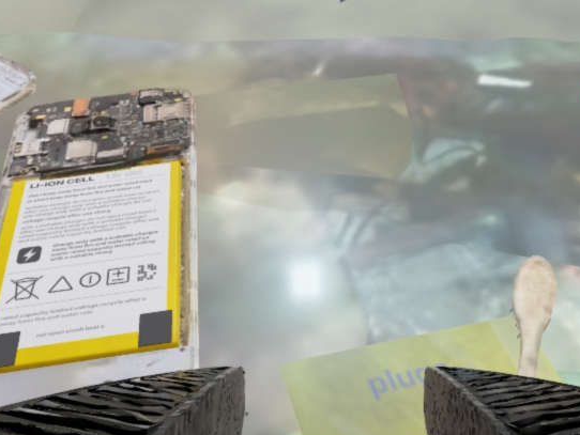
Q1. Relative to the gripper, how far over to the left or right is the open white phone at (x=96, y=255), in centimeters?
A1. 8.4 centimeters to the left, roughly.

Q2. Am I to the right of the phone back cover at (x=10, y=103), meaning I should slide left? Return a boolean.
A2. True

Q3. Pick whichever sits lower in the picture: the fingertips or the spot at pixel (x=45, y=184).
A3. The fingertips are lower in the picture.

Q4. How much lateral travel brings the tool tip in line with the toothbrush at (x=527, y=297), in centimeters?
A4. Should be 6.0 centimeters to the right.

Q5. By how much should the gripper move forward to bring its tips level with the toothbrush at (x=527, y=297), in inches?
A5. 3.0 inches along the approach axis.

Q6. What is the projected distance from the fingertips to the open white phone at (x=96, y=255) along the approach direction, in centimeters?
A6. Something like 10.5 centimeters.

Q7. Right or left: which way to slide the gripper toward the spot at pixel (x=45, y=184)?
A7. left

